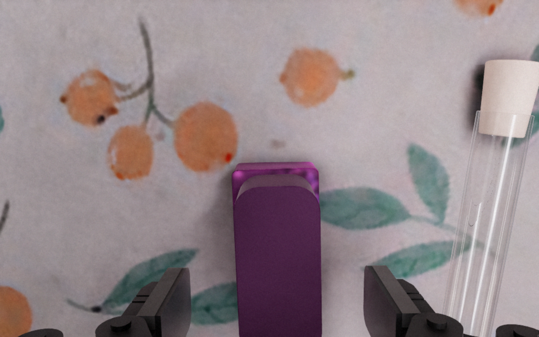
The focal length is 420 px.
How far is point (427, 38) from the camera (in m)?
0.165
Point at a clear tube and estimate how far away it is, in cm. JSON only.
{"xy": [496, 134], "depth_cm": 15.4}
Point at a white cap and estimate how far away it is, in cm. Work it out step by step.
Location: (519, 81)
Edges: (508, 113), (513, 59)
Size in pixels = sqrt((513 - 508)**2 + (113 - 59)**2) = 54 px
Physical size ~ 1.9 cm
Depth = focal length * physical size / size in pixels = 420 * 1.9 / 54 = 14.8 cm
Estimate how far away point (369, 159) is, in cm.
17.0
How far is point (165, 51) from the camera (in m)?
0.165
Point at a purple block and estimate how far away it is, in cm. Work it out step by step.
Location: (275, 299)
Edges: (234, 250), (321, 249)
Size in pixels = sqrt((321 - 234)**2 + (250 - 249)**2) = 87 px
Physical size ~ 2.8 cm
Depth = focal length * physical size / size in pixels = 420 * 2.8 / 87 = 13.5 cm
